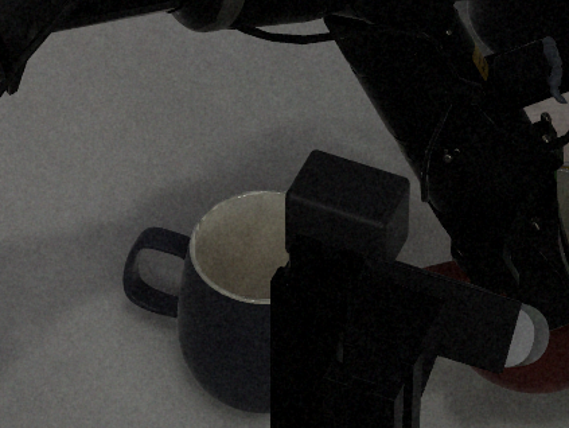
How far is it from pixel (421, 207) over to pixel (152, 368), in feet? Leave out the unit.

0.6

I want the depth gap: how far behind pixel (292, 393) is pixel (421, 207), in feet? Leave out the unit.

1.8

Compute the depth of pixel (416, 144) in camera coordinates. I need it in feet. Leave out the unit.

6.5

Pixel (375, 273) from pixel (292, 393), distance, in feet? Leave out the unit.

0.2

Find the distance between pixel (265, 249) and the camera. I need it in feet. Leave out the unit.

7.2

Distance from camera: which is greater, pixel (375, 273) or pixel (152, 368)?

pixel (152, 368)

